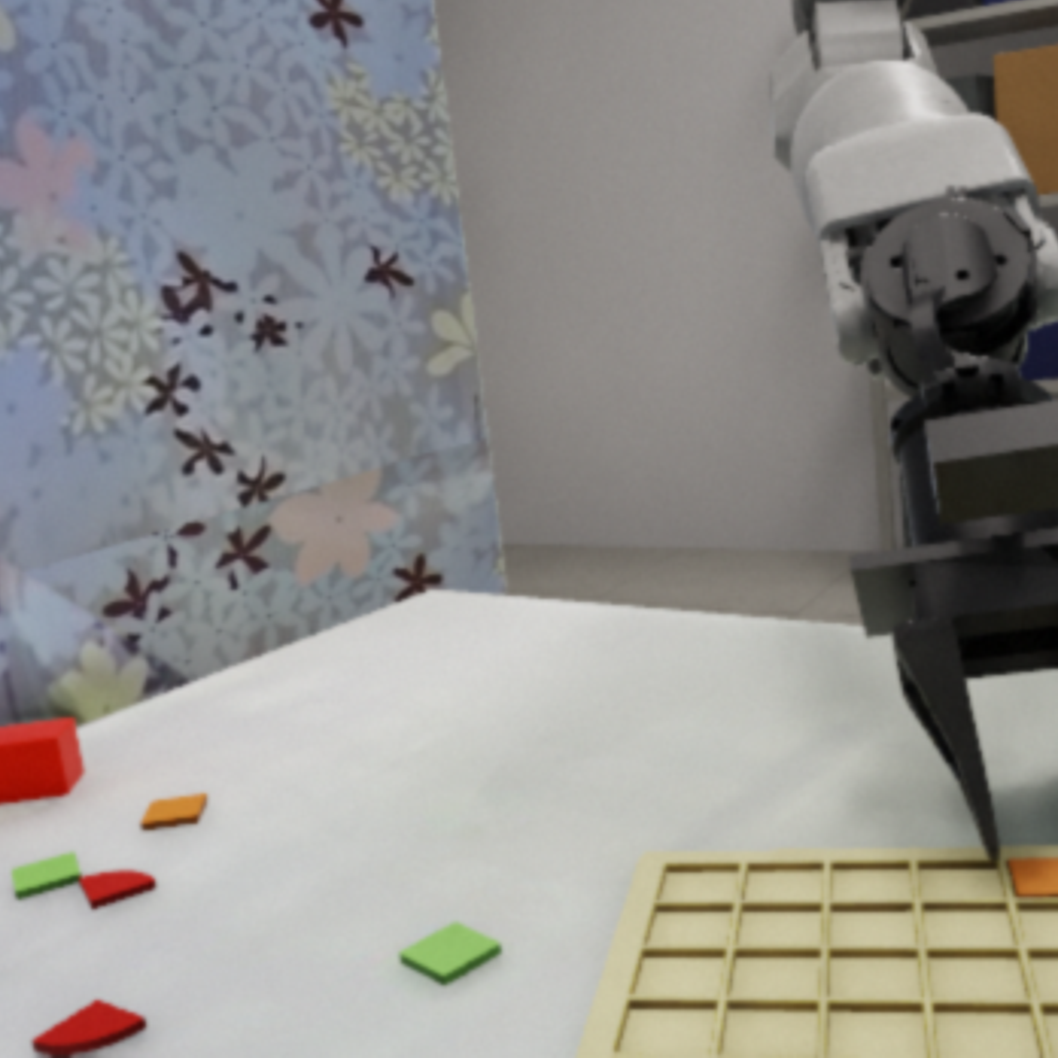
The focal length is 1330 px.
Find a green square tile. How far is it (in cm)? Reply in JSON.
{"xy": [460, 947], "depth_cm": 44.4}
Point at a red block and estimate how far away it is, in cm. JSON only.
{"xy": [56, 743], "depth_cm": 62.4}
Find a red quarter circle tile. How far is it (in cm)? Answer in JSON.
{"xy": [71, 1041], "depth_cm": 41.5}
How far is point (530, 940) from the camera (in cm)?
45.2
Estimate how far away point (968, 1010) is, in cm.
37.6
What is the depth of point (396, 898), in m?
0.49
